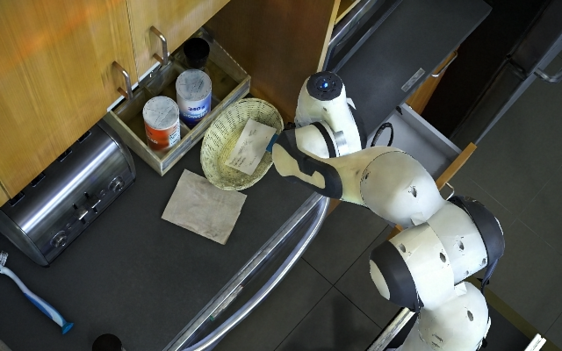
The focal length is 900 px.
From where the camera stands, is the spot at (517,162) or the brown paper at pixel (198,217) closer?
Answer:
the brown paper at pixel (198,217)
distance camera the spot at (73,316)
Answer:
around 193 cm
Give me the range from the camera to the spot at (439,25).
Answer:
around 225 cm
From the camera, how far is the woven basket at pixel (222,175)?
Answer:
around 206 cm
